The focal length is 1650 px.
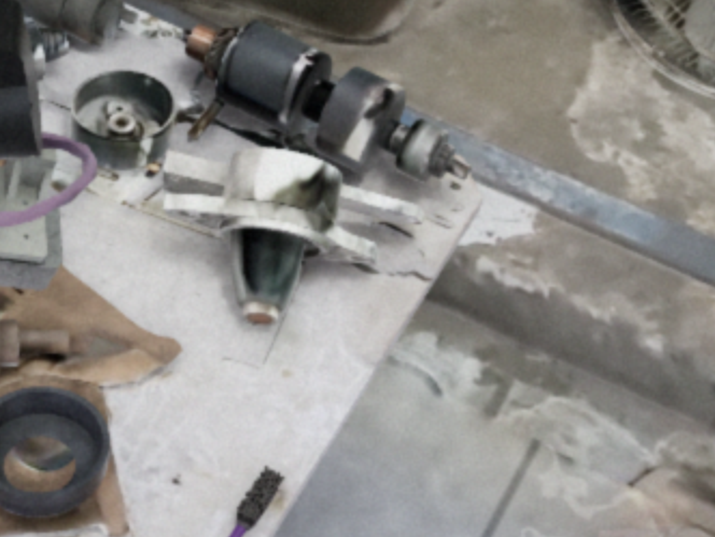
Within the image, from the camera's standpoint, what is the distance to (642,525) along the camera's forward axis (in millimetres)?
1554

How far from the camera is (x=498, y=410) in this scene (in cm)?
161.5

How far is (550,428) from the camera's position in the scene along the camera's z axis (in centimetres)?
161.1

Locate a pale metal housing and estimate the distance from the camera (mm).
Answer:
(259,195), 1000 mm

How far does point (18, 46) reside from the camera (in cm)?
70.5

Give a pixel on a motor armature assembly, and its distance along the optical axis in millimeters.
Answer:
(276,83), 1098 millimeters

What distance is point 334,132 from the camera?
1091mm

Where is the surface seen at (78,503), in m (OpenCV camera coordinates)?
(-0.154, 0.129, 0.909)

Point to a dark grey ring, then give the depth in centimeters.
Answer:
(57, 406), 94.4 centimeters

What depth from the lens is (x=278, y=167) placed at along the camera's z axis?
1004 mm

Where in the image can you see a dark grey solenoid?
(89, 16)

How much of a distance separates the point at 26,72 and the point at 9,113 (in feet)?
0.06

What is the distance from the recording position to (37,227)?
81.1 cm

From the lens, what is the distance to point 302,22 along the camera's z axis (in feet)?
5.82

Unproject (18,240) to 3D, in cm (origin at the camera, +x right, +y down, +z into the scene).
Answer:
(-16.5, -1.4, 80.1)
